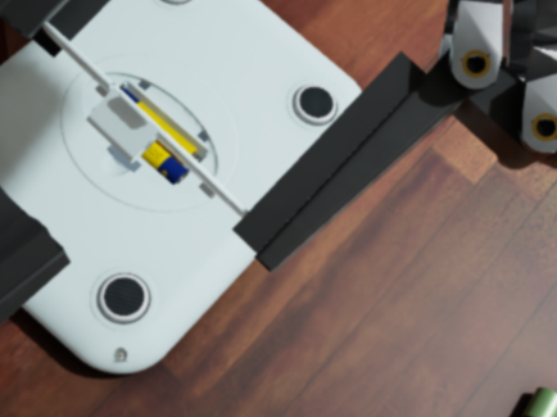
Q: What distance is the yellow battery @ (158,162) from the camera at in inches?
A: It's roughly 16.1 inches from the lens.
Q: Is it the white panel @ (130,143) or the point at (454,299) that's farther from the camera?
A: The more distant is the point at (454,299).
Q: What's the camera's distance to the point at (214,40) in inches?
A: About 17.1 inches.
